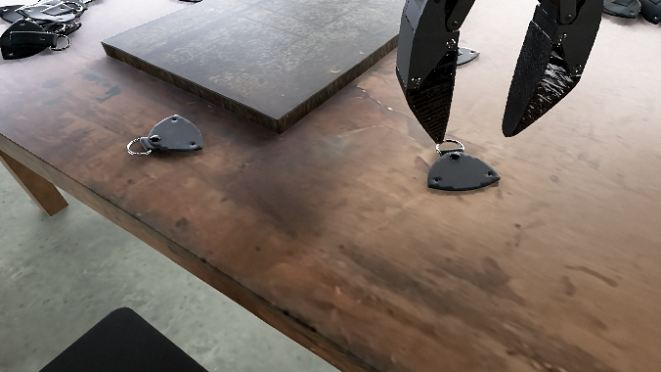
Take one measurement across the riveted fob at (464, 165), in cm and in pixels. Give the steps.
Physical span ≈ 4.3 cm
Edge pixels: (431, 165), (490, 165)
Span in pixels = 490 - 431 = 59 px
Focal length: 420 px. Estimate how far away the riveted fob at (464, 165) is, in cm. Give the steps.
Depth = focal length * physical span / span in pixels = 420 * 4.3 / 59 = 30.6 cm
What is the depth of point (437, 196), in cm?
28.5
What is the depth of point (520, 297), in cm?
23.3
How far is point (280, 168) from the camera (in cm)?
30.1
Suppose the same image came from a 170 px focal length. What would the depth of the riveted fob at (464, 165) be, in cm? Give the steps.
Depth = focal length * physical span / span in pixels = 170 * 4.3 / 59 = 12.4 cm
